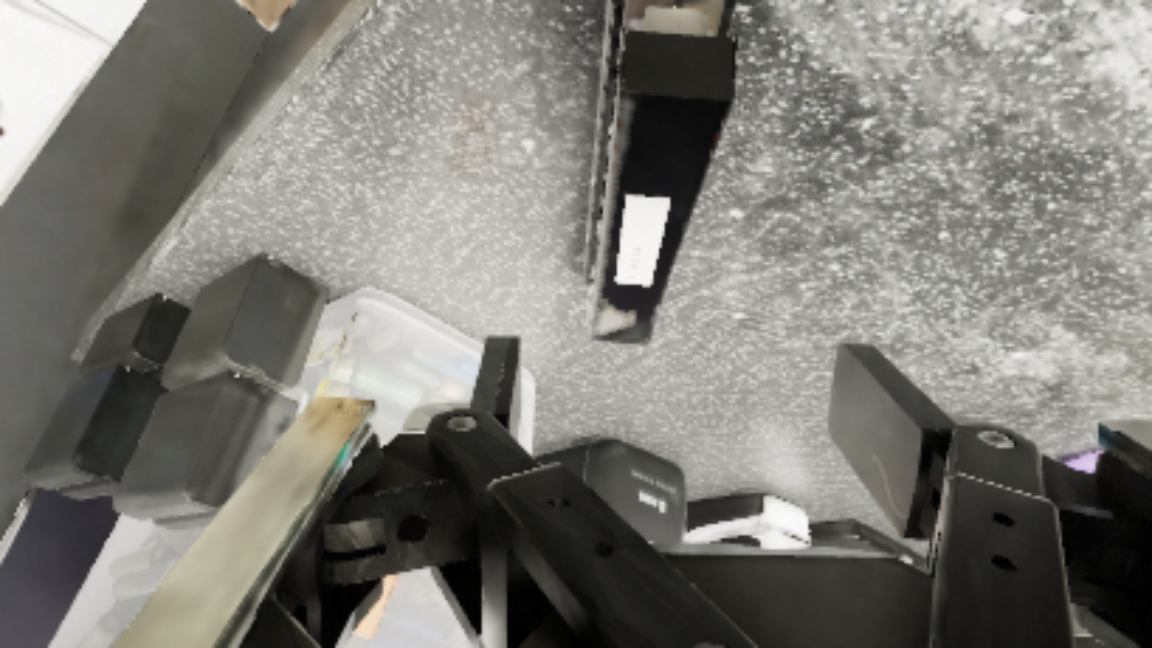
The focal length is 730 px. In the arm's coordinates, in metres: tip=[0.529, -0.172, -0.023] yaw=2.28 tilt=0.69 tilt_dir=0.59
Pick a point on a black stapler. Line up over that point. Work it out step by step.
Black stapler: at (668, 74)
Spot straight below the gripper: (674, 191)
Error right in the picture ≈ -0.007 m
Error up in the picture ≈ 0.038 m
Picture right, in the arm's axes = (cos(yaw), sin(yaw)) = (cos(2.28), sin(2.28)) = (-0.651, 0.759)
Picture up, in the arm's axes = (-sin(yaw), cos(yaw)) = (-0.759, -0.651)
Move = error right × picture right + error up × picture up = -0.007 × (-0.651, 0.759) + 0.038 × (-0.759, -0.651) = (-0.024, -0.030) m
Goal = tip + move = (0.529, -0.172) + (-0.024, -0.030) = (0.505, -0.202) m
Length of the move = √((-0.024)² + (-0.030)²) = 0.038 m
Lined up to begin with (within 0.02 m)? 0.038 ≥ 0.02, so no
